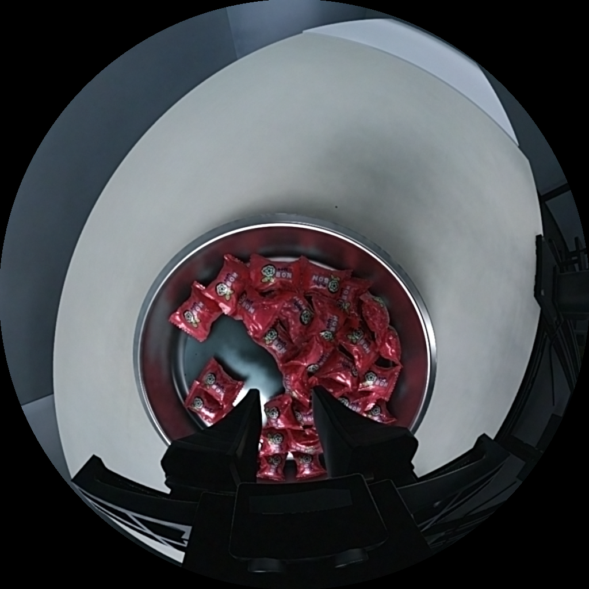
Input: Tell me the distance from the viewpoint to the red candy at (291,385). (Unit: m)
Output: That's 0.134 m.
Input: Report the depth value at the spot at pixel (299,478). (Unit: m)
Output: About 0.129 m.
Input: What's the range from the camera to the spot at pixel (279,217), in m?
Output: The spot at pixel (279,217) sits about 0.124 m away.
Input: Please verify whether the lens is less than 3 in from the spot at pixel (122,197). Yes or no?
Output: No.
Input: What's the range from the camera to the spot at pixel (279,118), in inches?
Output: It's roughly 6.7 in from the lens.
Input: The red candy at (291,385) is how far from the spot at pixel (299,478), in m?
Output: My estimate is 0.100 m.
